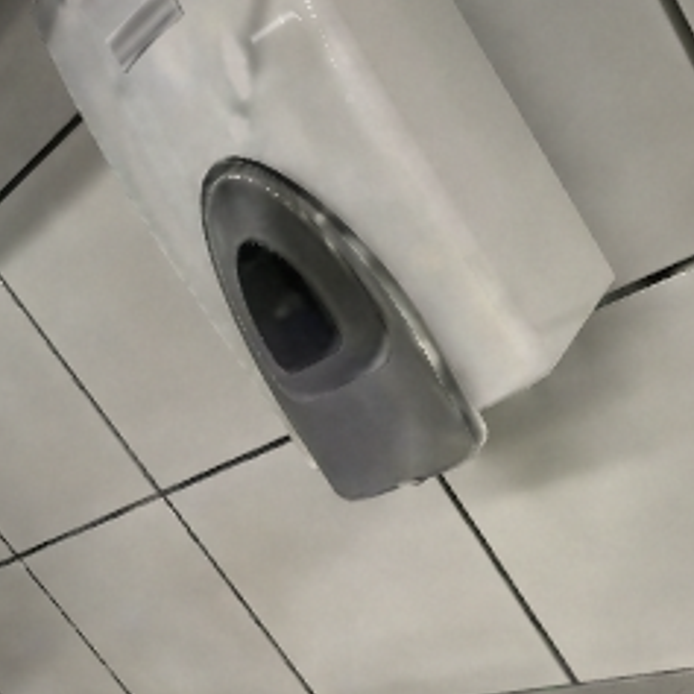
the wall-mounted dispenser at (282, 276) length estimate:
14.1 cm.
